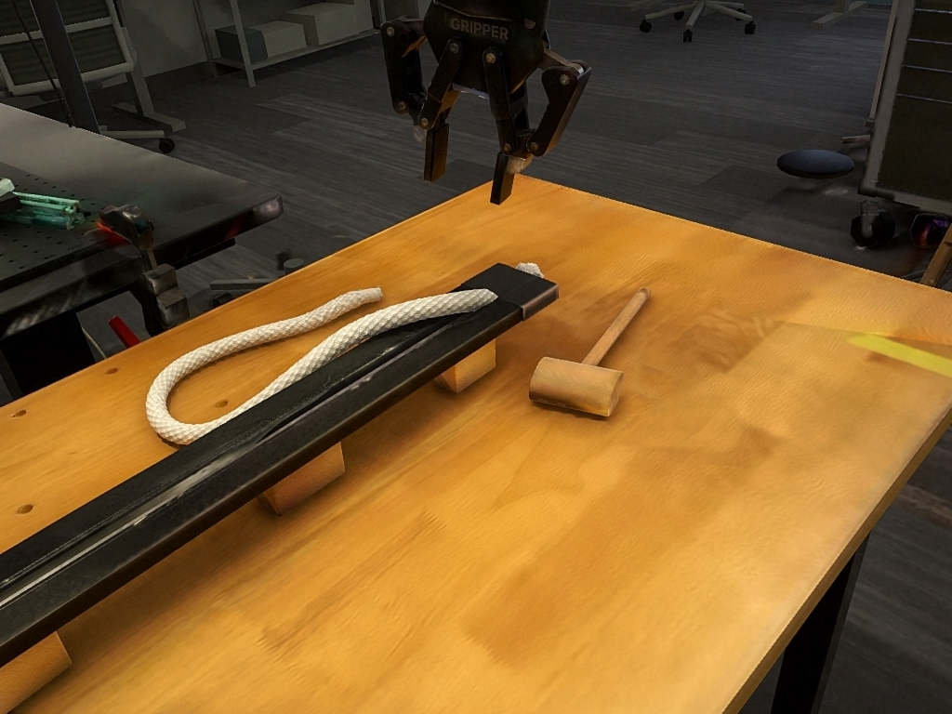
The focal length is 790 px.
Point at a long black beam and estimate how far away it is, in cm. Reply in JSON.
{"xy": [123, 525], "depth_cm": 47.6}
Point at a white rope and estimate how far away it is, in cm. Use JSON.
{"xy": [154, 413], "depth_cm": 62.6}
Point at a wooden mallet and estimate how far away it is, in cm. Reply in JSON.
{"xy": [554, 374], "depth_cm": 60.6}
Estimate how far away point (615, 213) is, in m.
0.910
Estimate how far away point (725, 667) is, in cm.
42.1
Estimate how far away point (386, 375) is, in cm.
57.3
